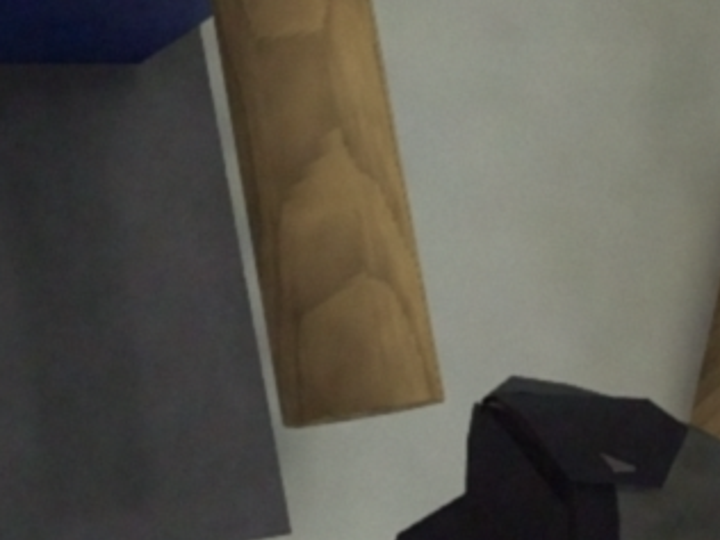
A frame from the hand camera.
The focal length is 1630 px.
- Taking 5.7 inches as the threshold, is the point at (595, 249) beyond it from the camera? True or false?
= True
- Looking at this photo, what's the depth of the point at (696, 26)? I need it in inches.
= 12.3
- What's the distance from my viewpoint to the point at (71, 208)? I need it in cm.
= 21.3
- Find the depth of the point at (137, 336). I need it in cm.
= 21.4
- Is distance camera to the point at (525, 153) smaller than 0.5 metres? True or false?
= True
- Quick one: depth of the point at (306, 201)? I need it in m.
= 0.161
